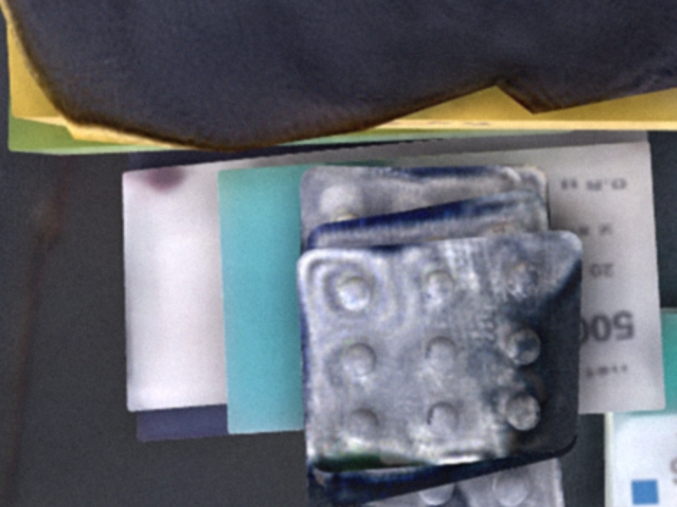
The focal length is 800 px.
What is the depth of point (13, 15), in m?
0.161
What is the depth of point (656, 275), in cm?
20.4
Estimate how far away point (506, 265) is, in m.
0.186
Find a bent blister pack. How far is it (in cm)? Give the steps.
Position in the image: (406, 359)
Endpoints: (301, 362), (580, 341)
Size in the image = √((580 − 301)² + (362 − 341)²) = 280 px
Actual size ≈ 6.5 cm
Distance from the camera = focal length × actual size ÷ size in the image = 800 × 6.5 ÷ 280 = 18.6 cm
